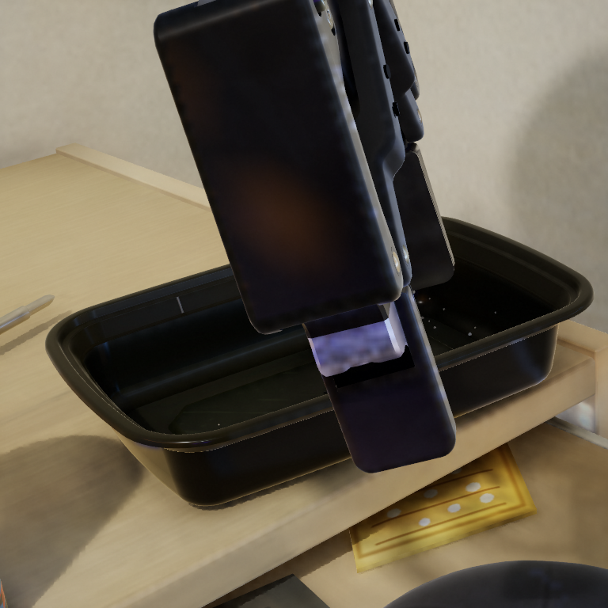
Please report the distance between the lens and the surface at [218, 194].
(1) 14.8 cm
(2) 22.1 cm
2
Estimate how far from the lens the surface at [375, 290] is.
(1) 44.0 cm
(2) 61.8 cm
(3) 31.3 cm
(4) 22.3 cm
4
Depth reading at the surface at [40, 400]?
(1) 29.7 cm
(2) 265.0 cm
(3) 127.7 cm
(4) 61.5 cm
4
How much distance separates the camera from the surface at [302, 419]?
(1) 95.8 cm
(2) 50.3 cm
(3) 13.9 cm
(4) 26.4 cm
2
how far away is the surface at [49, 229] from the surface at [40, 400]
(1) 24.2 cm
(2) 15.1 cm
1
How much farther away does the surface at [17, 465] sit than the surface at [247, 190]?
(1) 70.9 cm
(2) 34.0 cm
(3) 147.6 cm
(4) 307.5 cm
2
